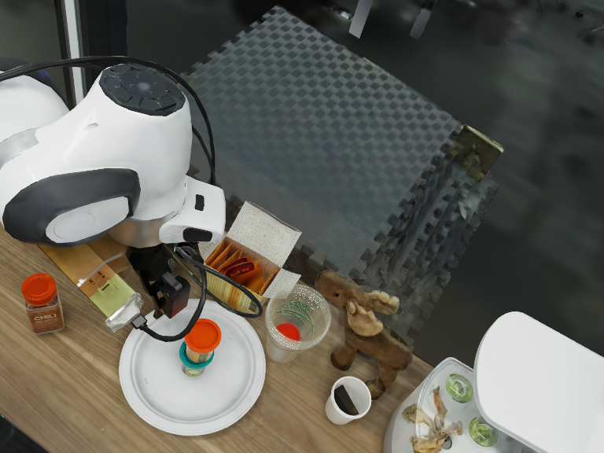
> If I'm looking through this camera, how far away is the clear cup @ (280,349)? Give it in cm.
80
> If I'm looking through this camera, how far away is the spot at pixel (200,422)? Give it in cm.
75
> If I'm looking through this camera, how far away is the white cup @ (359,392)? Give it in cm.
82
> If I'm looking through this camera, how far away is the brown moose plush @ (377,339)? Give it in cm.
80
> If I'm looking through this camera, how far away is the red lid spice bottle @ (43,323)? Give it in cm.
77
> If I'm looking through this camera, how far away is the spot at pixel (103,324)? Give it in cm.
83
